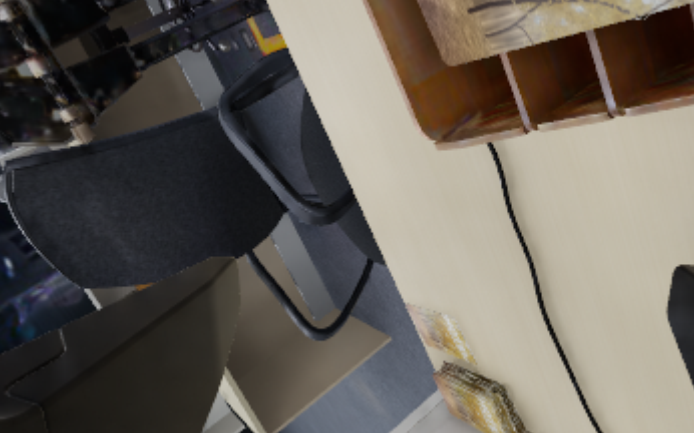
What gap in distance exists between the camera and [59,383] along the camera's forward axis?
0.066 m

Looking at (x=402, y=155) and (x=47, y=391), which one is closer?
(x=47, y=391)

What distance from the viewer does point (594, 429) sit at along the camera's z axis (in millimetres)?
488

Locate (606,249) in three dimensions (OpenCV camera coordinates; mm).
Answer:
(152, 19, 363)

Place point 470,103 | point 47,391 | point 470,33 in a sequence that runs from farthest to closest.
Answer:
point 470,103
point 470,33
point 47,391

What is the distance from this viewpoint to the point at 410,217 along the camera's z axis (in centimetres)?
54.5

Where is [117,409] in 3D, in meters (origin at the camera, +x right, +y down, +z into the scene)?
(-0.025, 0.021, 0.074)

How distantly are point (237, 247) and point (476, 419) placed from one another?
80.6cm

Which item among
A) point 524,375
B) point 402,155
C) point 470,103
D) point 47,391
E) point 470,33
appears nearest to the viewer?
point 47,391

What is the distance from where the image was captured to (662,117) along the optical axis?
0.281m

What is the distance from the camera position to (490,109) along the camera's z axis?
0.211 m

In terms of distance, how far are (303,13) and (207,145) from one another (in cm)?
65.7

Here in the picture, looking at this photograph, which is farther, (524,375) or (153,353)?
(524,375)

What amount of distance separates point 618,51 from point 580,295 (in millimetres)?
275

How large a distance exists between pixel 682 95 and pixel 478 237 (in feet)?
1.047

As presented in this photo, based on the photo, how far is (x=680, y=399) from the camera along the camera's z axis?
15.09 inches

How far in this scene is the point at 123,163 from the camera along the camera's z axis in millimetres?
1044

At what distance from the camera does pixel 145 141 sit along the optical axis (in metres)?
1.023

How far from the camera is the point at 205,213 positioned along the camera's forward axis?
1244mm

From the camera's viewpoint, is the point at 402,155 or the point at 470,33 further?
the point at 402,155

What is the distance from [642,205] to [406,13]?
0.197m

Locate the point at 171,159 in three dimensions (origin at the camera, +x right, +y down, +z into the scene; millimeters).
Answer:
(-294, -99, 1099)

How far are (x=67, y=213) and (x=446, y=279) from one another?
0.748 m
